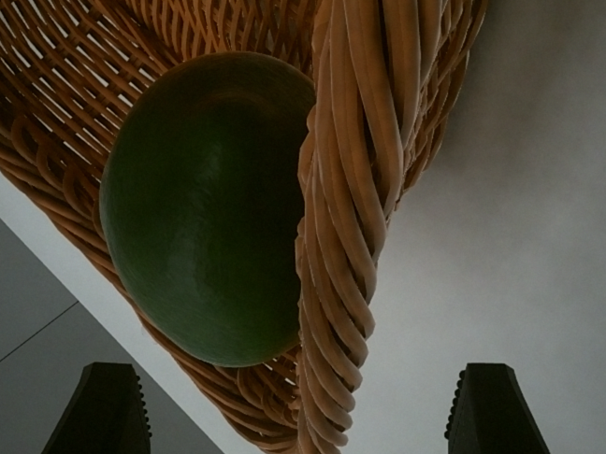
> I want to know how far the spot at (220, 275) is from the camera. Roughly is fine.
about 16cm
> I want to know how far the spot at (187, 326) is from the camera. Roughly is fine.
about 17cm
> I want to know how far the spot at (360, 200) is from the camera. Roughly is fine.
about 10cm
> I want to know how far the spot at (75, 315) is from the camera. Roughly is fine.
about 110cm
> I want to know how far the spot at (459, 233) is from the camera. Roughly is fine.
about 23cm
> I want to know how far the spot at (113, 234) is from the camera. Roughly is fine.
about 17cm
